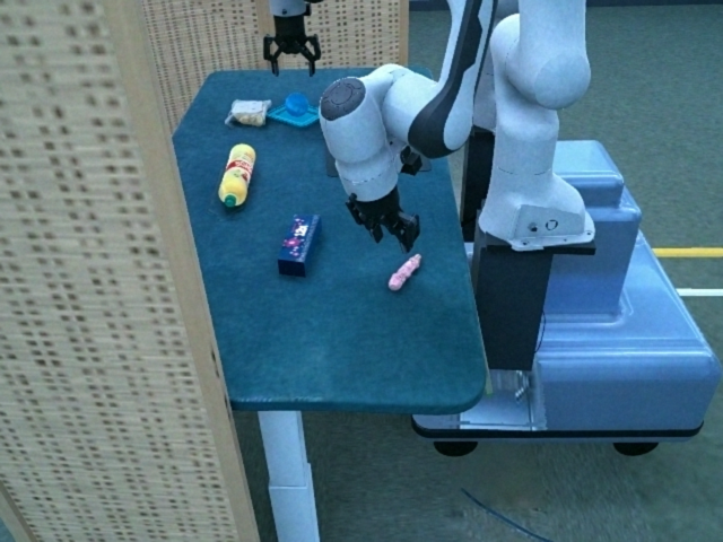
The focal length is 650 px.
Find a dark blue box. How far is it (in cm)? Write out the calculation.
Pixel: (302, 235)
Edges: (284, 239), (315, 250)
Span in the image = √((315 − 284)² + (250 − 239)²) = 33 px
Real span ≈ 6.1 cm
Depth = focal length × real span / span in the image = 650 × 6.1 / 33 = 120.2 cm
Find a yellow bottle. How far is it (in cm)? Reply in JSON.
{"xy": [240, 178], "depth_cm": 138.9}
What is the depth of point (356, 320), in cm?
109.3
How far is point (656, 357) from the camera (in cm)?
147.6
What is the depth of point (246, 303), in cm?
113.7
